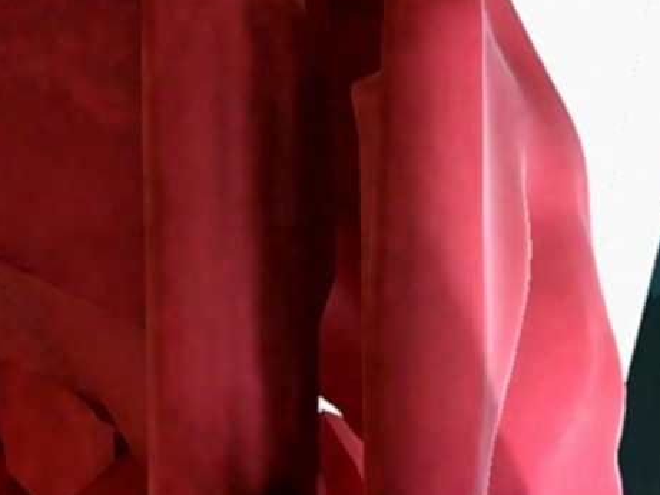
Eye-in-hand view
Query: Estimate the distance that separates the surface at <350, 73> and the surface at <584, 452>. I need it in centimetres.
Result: Straight line: 5.1 cm.
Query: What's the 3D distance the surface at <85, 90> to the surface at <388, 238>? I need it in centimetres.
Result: It's about 6.3 cm.
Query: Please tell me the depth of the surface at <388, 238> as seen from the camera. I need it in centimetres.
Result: Its depth is about 6.4 cm.
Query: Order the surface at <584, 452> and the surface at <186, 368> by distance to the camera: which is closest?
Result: The surface at <186, 368>, by the look of it.
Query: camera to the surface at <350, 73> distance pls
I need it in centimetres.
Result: Around 12.7 cm.
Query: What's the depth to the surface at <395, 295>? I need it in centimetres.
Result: Estimated at 6.5 cm.
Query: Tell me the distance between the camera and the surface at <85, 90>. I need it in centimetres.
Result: Roughly 11.7 cm from the viewpoint.
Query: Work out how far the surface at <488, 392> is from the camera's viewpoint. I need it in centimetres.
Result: The depth is 7.4 cm.
